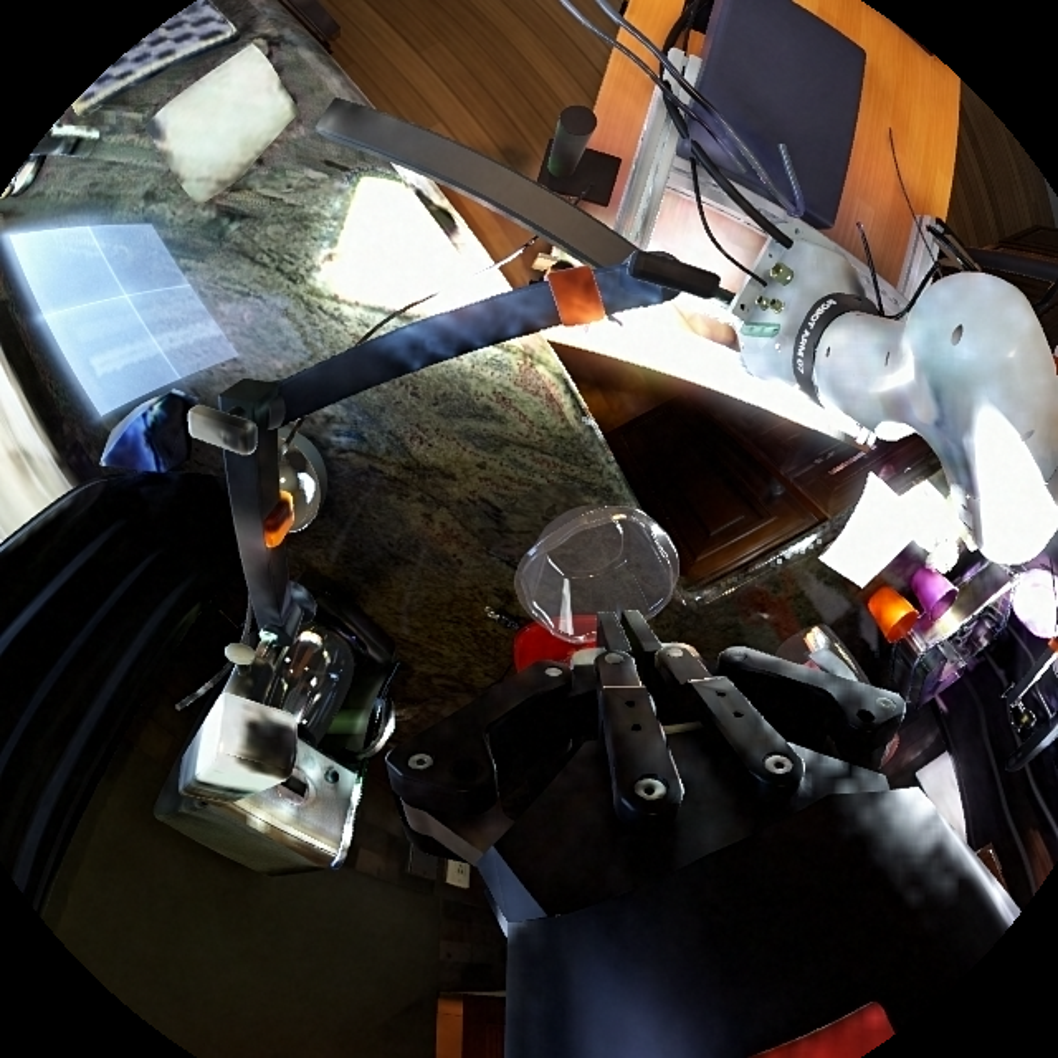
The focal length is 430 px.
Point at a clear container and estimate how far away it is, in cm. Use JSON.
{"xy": [557, 569], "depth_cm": 54.8}
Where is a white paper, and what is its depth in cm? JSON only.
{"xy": [862, 554], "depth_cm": 55.3}
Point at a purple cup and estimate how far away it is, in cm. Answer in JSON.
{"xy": [939, 602], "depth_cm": 55.5}
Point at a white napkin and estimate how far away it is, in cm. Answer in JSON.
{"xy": [207, 167], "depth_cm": 25.8}
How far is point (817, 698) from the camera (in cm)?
8.9
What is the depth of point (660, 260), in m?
0.127
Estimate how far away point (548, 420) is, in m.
0.447
